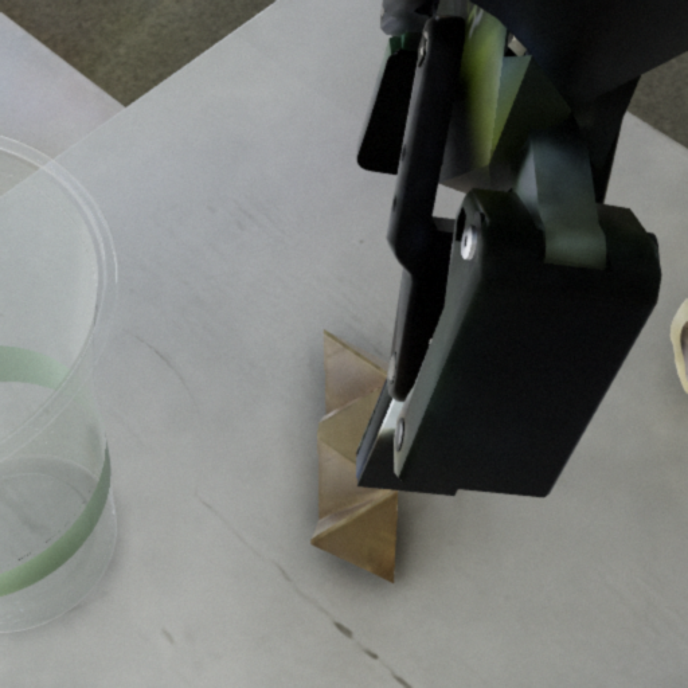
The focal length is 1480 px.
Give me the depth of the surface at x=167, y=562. Around 38.3 centimetres
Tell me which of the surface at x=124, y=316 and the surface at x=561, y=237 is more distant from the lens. The surface at x=124, y=316
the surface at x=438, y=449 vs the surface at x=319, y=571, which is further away The surface at x=319, y=571
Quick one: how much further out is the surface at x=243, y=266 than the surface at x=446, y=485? Around 18.9 centimetres
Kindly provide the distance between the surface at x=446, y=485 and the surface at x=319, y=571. Around 13.7 centimetres
